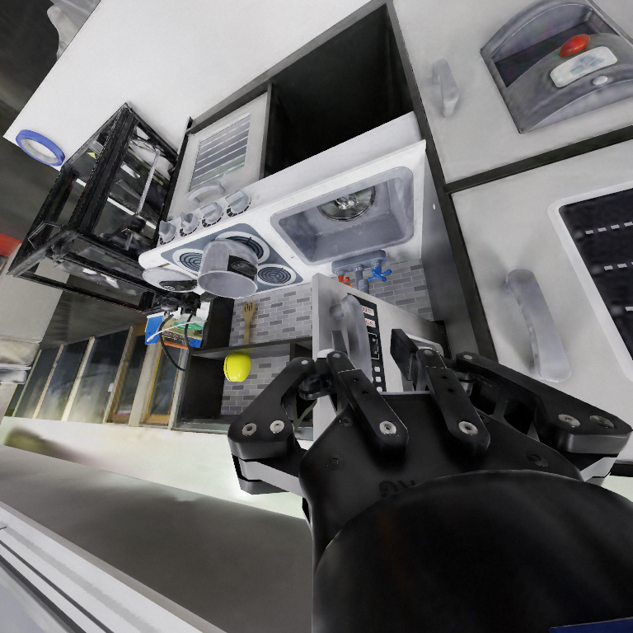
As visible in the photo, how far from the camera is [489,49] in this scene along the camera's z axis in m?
0.305

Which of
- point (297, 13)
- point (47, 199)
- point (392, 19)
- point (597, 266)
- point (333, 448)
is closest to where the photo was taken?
point (333, 448)

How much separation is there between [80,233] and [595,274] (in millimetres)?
865

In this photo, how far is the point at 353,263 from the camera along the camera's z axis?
52.0 centimetres

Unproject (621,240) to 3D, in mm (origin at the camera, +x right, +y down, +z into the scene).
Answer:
(266, -66, 191)

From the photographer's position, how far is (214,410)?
24.26 inches

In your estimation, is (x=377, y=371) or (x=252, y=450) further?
(x=377, y=371)

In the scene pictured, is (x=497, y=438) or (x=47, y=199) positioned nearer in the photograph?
(x=497, y=438)

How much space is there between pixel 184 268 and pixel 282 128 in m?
0.445

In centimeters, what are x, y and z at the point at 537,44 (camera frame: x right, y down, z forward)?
(29.3, -36.0, 29.0)

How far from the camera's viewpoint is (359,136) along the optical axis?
0.369 metres

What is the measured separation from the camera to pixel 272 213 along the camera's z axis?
15.73 inches

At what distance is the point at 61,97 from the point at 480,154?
3.665 ft

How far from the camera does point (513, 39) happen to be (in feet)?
0.942

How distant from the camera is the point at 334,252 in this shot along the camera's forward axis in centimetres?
52.8

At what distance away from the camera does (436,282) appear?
14.83 inches

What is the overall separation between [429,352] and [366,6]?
2.653 feet

